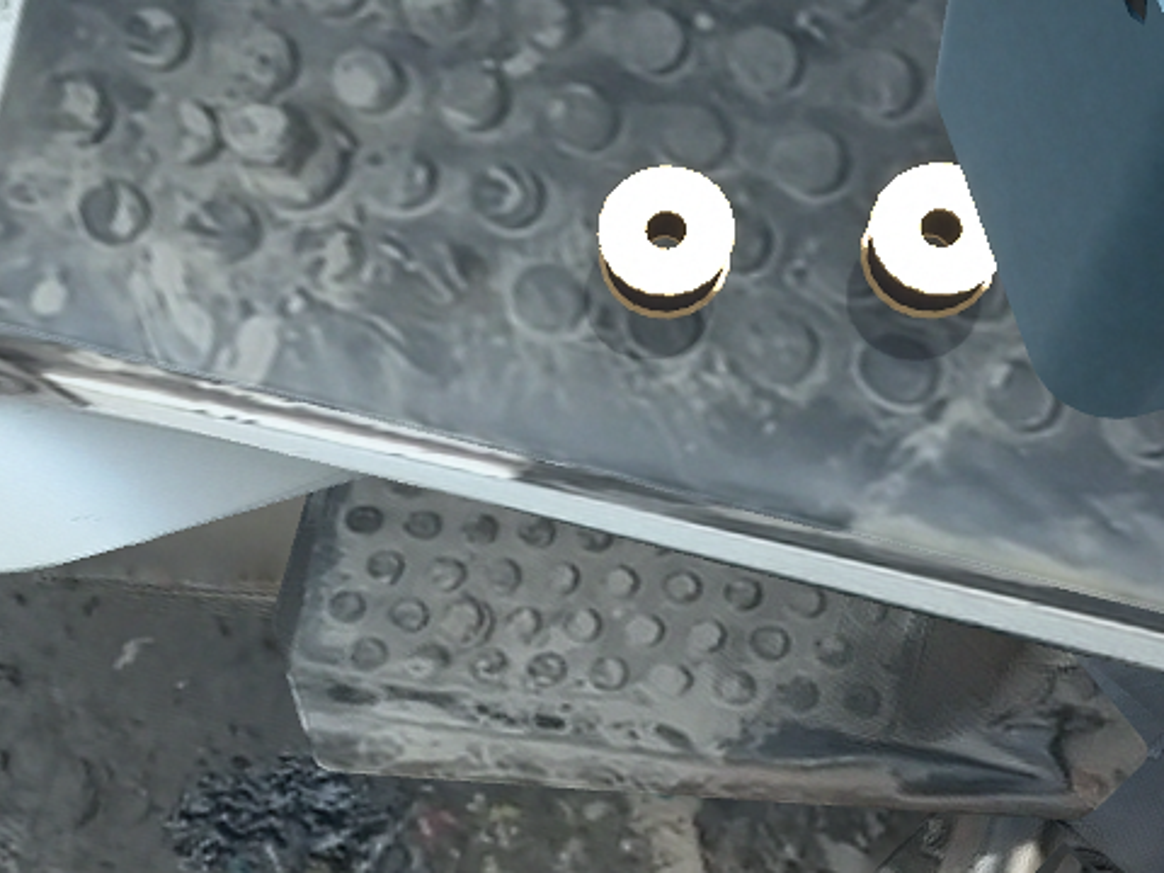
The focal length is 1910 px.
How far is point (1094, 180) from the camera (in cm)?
15.0
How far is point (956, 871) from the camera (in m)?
1.221
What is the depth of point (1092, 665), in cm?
121.9
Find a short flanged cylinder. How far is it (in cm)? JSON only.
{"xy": [638, 287], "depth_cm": 36.5}
